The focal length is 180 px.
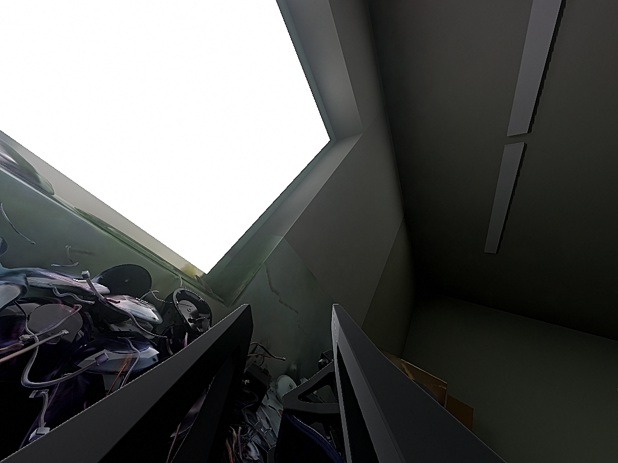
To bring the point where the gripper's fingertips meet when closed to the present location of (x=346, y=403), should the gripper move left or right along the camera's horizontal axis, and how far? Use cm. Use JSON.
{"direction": "right", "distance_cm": 1.9}

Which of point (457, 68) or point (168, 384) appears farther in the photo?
point (457, 68)

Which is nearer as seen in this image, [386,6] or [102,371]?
[102,371]

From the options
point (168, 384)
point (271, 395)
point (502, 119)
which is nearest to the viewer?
point (168, 384)

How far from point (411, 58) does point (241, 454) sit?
196.5 centimetres

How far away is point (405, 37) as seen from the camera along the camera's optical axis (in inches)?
45.87

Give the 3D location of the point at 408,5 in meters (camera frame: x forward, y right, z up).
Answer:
(1.070, 0.591, 1.346)

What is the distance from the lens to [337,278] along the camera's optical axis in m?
1.16

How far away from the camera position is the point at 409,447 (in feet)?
0.08

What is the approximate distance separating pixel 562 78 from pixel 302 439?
6.311 feet

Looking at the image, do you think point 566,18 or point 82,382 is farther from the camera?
point 566,18

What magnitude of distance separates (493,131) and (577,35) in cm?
46.9

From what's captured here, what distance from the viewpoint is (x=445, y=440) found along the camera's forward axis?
26 mm

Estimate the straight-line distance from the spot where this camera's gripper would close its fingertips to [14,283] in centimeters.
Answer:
40.0

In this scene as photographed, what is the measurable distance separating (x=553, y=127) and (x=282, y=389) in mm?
2127

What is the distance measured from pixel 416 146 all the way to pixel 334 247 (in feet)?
4.17

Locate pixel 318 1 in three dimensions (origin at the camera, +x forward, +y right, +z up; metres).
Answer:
(0.896, 0.047, 1.149)

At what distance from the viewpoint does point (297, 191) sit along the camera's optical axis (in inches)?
42.19

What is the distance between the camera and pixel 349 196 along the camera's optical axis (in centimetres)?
117.7

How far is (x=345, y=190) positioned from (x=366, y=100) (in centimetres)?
67.2

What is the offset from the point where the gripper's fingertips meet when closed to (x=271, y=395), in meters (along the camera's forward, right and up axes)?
(0.650, -0.146, -0.629)

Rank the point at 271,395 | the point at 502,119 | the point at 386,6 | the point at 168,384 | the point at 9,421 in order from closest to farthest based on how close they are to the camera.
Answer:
the point at 168,384, the point at 9,421, the point at 271,395, the point at 386,6, the point at 502,119

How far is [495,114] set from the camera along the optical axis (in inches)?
47.82

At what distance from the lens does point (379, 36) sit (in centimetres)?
122.0

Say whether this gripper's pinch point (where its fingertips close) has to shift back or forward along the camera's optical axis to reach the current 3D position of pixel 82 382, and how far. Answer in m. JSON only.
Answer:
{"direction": "forward", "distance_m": 0.127}

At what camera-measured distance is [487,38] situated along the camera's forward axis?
3.333 feet

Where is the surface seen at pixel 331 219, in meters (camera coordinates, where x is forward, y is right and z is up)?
(1.050, 0.129, 0.069)
